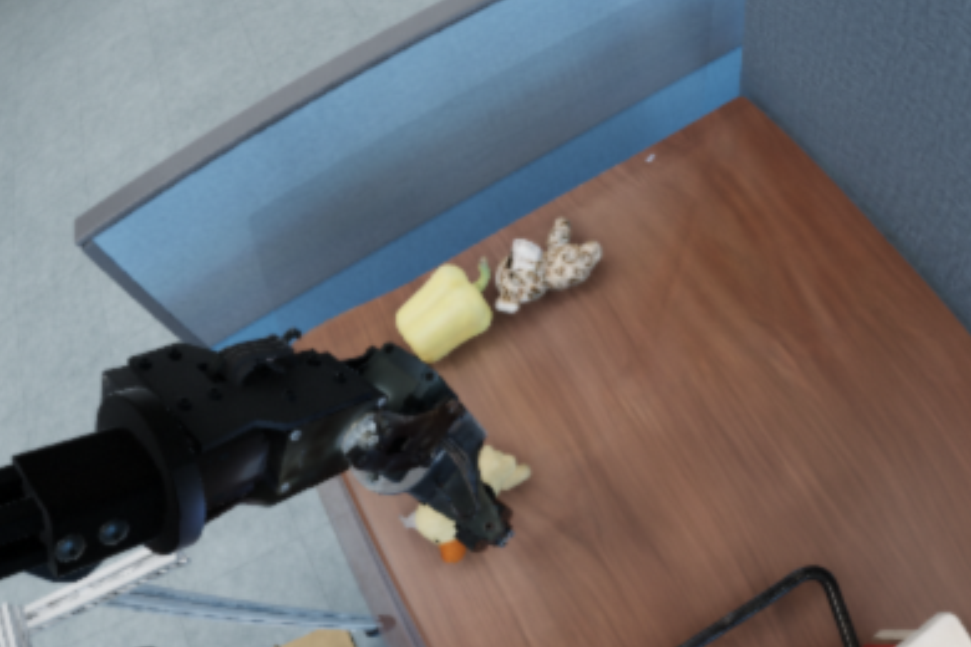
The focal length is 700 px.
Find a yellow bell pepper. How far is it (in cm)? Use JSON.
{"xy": [464, 307], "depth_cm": 42.8}
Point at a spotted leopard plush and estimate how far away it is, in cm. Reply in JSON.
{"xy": [531, 267], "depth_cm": 44.2}
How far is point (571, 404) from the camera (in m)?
0.42
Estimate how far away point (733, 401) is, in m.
0.40
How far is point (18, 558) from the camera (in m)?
0.14
